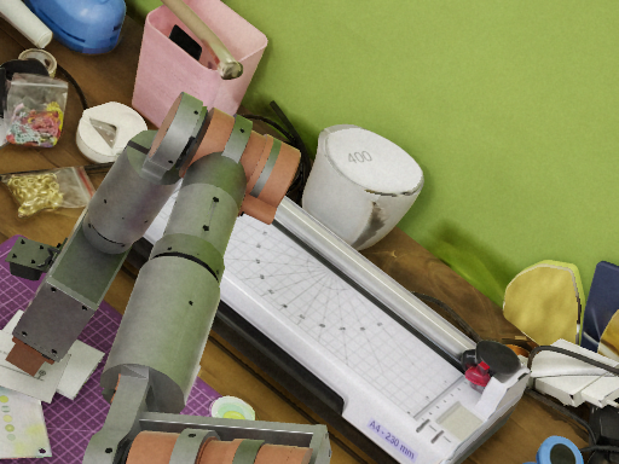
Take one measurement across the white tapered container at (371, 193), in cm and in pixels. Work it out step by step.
Actual span: about 9.6 cm
Edges: (316, 151), (402, 217)
Apparent span = sqrt((402 - 316)^2 + (217 - 151)^2) = 108 px
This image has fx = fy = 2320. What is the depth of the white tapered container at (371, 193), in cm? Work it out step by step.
Distance = focal length * actual span / apparent span = 2320 * 9.6 / 108 = 206.2 cm
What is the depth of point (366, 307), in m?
1.949
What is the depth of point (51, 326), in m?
1.760
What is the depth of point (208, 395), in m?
1.919
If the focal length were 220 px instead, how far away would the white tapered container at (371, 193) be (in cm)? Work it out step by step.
Distance = focal length * actual span / apparent span = 220 * 9.6 / 108 = 19.6 cm
